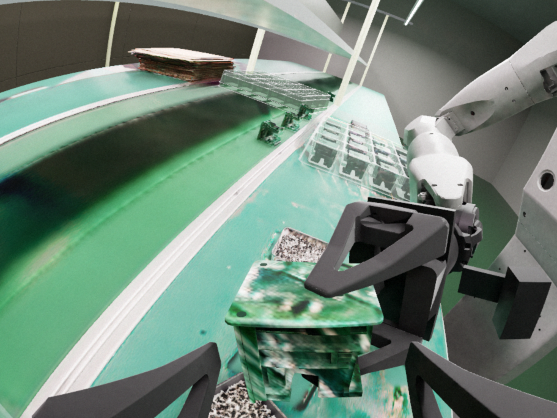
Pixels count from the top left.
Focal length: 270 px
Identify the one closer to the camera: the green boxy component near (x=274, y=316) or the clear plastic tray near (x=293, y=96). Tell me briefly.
Looks like the green boxy component.
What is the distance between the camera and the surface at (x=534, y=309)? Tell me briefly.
Roughly 10.2 cm from the viewpoint.
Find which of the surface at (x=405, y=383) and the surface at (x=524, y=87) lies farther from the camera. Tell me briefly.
Farther: the surface at (x=524, y=87)
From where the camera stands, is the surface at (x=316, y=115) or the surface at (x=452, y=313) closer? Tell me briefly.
The surface at (x=452, y=313) is the nearer one.
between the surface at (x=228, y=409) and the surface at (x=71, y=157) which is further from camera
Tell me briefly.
The farther one is the surface at (x=71, y=157).
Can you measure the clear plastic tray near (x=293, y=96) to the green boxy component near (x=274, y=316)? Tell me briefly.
Roughly 114.3 cm.
